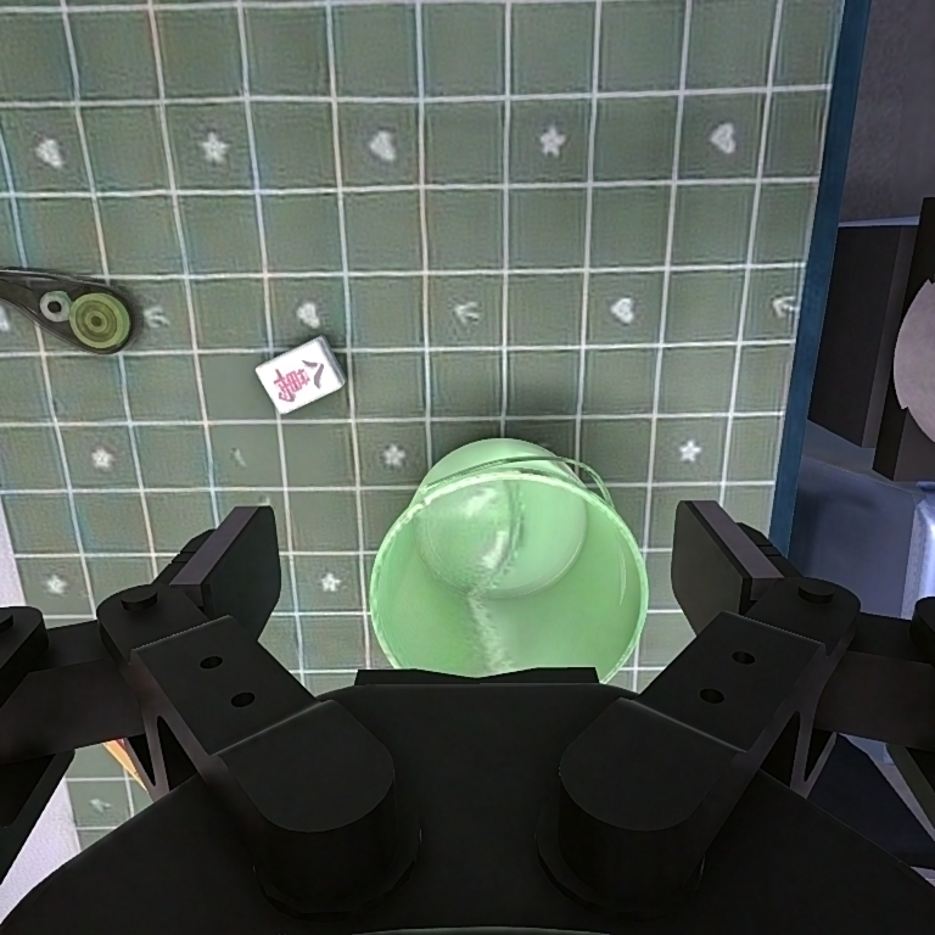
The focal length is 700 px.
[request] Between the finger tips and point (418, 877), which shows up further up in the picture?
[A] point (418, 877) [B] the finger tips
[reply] B
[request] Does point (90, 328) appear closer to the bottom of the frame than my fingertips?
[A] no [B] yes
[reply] A
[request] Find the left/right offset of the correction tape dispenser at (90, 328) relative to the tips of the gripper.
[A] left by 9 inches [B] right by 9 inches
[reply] A
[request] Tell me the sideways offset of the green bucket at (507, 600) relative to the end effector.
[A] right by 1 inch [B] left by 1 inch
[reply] A
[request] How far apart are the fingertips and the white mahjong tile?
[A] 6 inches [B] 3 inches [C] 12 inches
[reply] C
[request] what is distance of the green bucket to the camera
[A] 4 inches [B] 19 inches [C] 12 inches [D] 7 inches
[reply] B
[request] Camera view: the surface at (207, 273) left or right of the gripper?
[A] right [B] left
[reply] B
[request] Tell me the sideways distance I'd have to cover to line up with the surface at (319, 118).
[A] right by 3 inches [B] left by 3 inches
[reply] B
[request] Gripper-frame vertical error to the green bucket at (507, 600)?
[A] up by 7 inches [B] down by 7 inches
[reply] B
